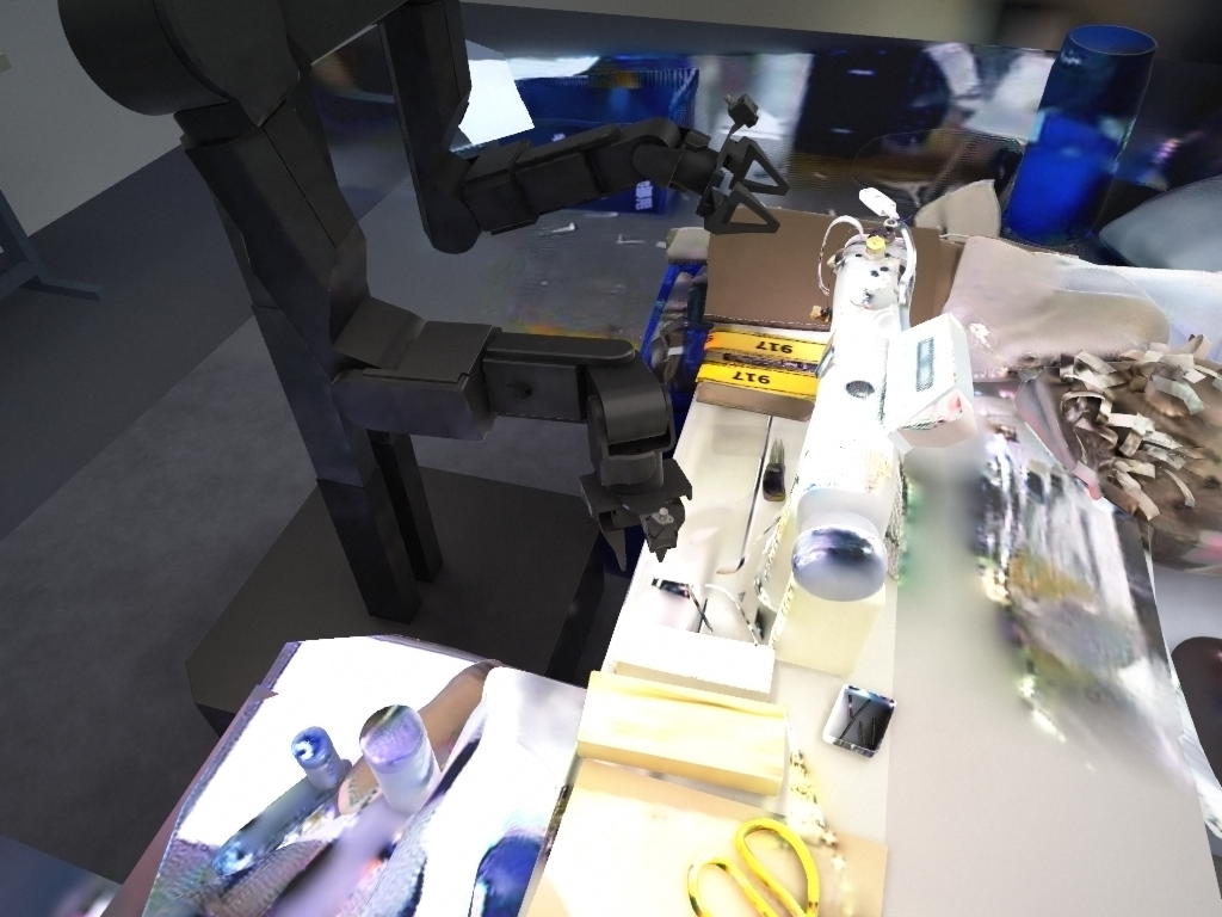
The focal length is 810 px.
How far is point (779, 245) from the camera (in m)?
1.381
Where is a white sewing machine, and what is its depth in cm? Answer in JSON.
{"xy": [838, 502], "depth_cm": 71.2}
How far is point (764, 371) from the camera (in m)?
1.149
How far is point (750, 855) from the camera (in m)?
0.675
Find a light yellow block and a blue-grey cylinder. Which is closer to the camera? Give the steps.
Light yellow block: at (713, 731), depth: about 73.3 cm
Blue-grey cylinder: at (272, 820), depth: about 92.8 cm
Depths: 73.3 < 92.8
Closer: light yellow block
